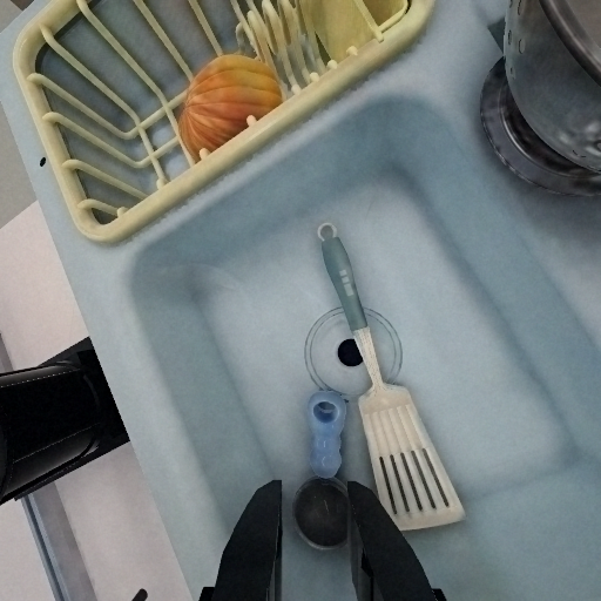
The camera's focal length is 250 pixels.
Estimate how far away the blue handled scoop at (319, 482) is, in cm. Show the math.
True size: about 9.1 cm
Opposite edges: (319, 391), (319, 550)
Size in the image = 550 - 391 = 159 px
Depth = focal length * true size / size in the image = 250 * 9.1 / 159 = 14.3 cm
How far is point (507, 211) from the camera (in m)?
0.09
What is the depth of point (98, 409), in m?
0.21
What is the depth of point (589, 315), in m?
0.09
